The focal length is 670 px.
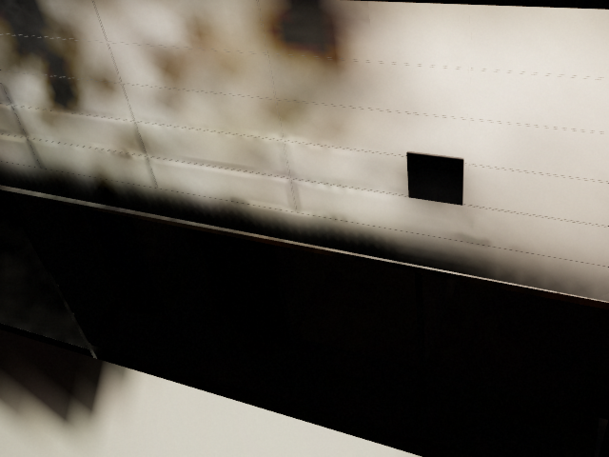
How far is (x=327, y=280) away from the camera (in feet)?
7.021

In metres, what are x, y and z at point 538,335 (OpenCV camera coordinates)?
(0.645, 0.296, 1.864)

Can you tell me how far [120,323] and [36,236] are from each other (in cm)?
55.8

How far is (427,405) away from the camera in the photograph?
1.943m

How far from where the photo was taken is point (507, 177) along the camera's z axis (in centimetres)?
131.7

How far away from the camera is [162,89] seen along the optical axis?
154.3 centimetres

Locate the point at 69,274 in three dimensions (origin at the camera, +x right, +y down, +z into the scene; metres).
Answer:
(-0.829, 0.163, 2.385)

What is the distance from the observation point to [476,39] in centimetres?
116.4

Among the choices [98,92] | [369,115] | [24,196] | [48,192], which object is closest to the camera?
[369,115]

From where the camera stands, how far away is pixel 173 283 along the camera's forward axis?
217.7cm

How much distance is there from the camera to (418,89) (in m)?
1.272

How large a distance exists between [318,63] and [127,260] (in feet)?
4.492

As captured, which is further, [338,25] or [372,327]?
[372,327]

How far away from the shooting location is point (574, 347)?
1.818 meters

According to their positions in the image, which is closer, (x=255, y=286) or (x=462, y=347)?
(x=462, y=347)

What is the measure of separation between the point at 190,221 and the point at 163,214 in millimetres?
88

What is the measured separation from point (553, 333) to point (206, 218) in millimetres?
1001

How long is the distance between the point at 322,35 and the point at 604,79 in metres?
0.507

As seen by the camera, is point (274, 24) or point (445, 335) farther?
point (445, 335)

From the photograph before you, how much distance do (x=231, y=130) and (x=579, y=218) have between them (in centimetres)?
76.4

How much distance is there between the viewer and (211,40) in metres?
1.397

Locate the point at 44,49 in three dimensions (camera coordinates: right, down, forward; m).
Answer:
(-0.624, -0.430, 1.617)

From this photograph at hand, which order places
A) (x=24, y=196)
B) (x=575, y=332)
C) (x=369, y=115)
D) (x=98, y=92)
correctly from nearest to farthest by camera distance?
(x=369, y=115) < (x=98, y=92) < (x=575, y=332) < (x=24, y=196)
